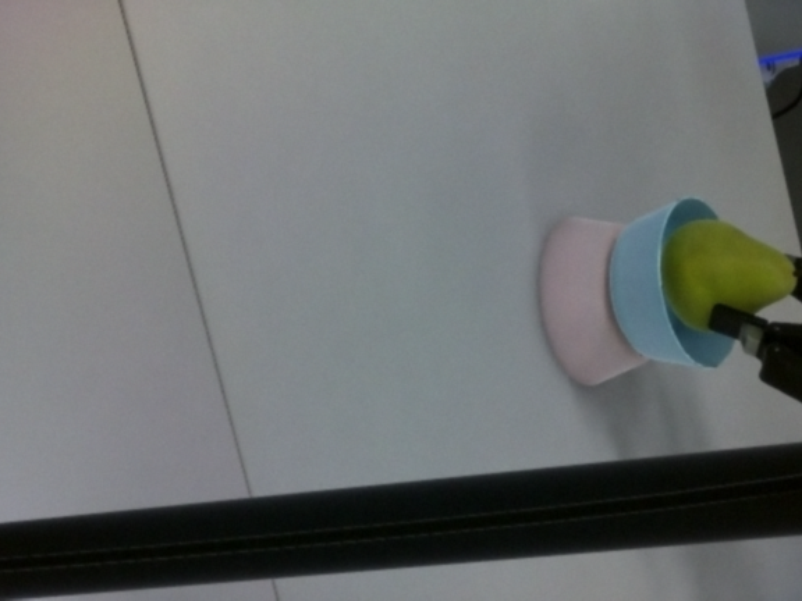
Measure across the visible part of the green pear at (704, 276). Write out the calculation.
True size ≈ 7.6 cm
Opposite edges: (667, 298), (765, 243)
Apparent size = √((765 − 667)² + (298 − 243)²) = 112 px
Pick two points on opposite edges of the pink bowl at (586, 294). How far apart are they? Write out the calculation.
True size ≈ 11.6 cm
Opposite edges: (575, 217), (602, 380)
Apparent size = √((602 − 575)² + (380 − 217)²) = 165 px
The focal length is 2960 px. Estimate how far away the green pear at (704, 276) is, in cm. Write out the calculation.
Distance = focal length × true size / apparent size = 2960 × 7.6 / 112 = 200.9 cm
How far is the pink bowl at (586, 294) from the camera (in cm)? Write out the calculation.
Distance = focal length × true size / apparent size = 2960 × 11.6 / 165 = 208.1 cm
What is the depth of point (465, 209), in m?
1.974
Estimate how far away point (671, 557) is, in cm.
215.7
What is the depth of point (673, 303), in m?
2.015
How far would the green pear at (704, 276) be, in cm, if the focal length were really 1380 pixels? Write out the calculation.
Distance = focal length × true size / apparent size = 1380 × 7.6 / 112 = 93.6 cm
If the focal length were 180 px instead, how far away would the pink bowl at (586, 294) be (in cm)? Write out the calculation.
Distance = focal length × true size / apparent size = 180 × 11.6 / 165 = 12.7 cm
